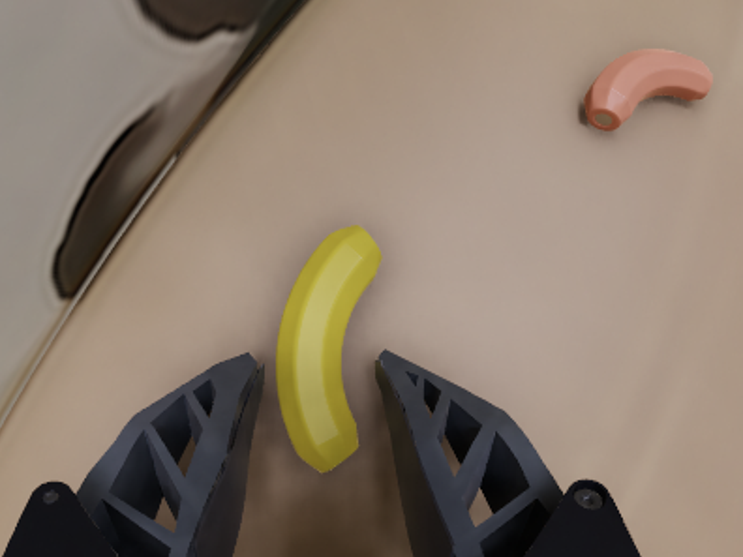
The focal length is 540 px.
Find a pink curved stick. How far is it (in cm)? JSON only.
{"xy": [659, 64], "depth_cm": 16.3}
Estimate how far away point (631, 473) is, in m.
0.14
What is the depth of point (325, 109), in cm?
17.4
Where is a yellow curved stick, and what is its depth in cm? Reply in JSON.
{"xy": [299, 366], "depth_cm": 13.4}
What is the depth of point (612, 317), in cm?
15.5
